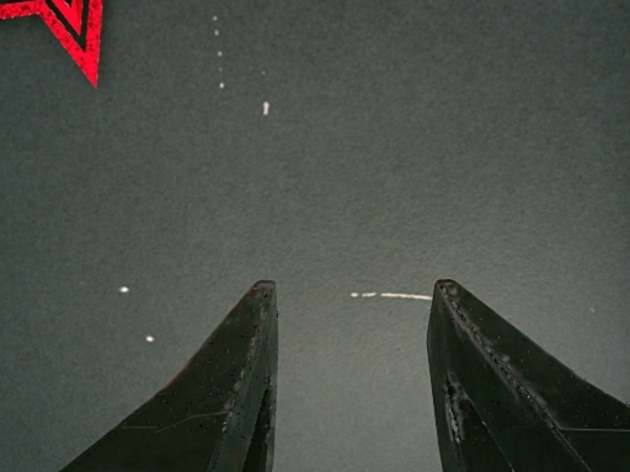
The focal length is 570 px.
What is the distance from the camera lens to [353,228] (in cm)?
25.3

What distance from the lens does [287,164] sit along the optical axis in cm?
24.7

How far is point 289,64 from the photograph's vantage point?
0.238 m

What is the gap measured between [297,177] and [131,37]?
0.090m

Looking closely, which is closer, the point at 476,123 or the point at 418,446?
the point at 476,123

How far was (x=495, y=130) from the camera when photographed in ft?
0.801

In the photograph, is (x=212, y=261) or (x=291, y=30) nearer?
(x=291, y=30)

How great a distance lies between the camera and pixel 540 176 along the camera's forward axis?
0.249m

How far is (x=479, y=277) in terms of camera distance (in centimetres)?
25.8

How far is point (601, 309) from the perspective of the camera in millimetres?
262

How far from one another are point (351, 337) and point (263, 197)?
0.077m

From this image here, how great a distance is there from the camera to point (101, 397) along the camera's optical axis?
271 millimetres

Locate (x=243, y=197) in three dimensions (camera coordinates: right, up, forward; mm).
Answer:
(-32, 17, 250)

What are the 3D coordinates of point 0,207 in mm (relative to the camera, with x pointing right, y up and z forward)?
(-139, 13, 250)

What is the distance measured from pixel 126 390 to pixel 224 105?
14.2 cm

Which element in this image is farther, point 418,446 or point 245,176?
point 418,446
